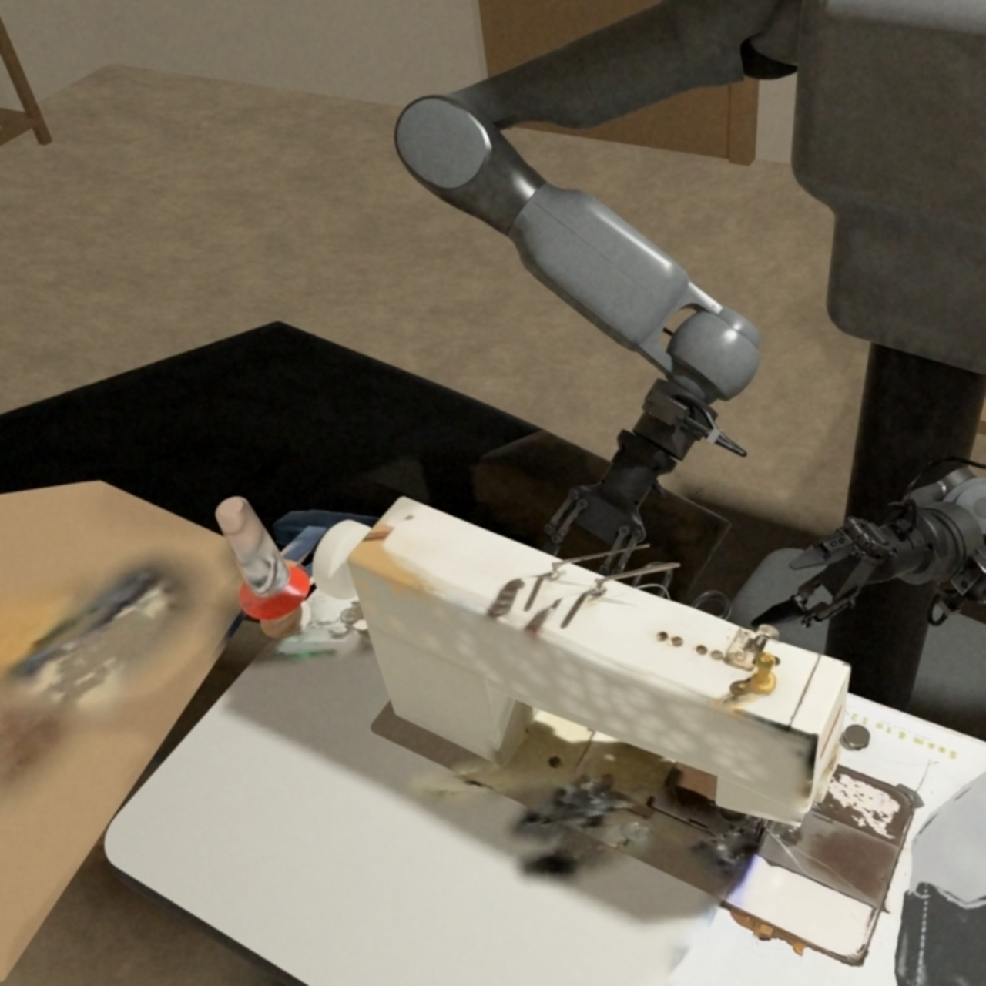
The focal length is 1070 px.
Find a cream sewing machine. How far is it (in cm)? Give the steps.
Pixel: (518, 628)
Opposite edges: (347, 559), (904, 827)
Apparent size = sqrt((904 - 347)^2 + (827 - 559)^2) = 618 px
Actual size ≈ 57.0 cm
Distance = focal length * actual size / apparent size = 1070 * 57.0 / 618 = 98.7 cm
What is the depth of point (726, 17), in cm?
100.1
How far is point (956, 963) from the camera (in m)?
0.89
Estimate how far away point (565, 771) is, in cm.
106.9
